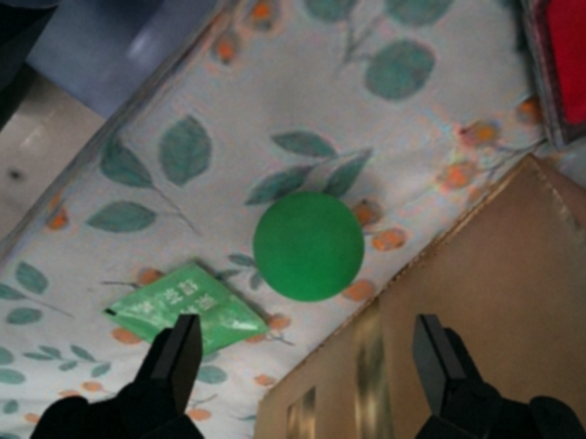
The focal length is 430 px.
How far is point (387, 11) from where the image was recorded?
187 mm

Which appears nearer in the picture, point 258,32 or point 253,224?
point 258,32

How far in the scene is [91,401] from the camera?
43.9 cm

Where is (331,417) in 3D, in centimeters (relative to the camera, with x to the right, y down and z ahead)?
(2.7, 14.1, 30.5)

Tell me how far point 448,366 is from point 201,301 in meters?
0.22

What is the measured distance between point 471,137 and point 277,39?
115 mm

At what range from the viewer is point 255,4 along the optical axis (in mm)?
188

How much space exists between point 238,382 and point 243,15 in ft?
1.08

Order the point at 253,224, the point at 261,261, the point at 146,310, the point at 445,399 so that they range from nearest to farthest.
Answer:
1. the point at 445,399
2. the point at 261,261
3. the point at 253,224
4. the point at 146,310

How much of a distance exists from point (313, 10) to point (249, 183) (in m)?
0.10

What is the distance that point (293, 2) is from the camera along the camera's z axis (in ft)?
0.61

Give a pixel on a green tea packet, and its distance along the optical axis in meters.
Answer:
(231, 327), 0.336 meters

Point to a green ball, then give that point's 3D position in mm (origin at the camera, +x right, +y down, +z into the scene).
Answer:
(312,243), at (10, 12, 212)

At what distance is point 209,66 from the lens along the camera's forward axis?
205mm

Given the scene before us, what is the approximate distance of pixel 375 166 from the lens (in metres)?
0.24

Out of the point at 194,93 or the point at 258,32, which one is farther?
the point at 194,93

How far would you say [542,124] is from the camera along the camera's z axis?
222 millimetres

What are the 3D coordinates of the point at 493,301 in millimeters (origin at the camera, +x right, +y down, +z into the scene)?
(103, 42, 219)

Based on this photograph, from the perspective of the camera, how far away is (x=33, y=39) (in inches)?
20.98
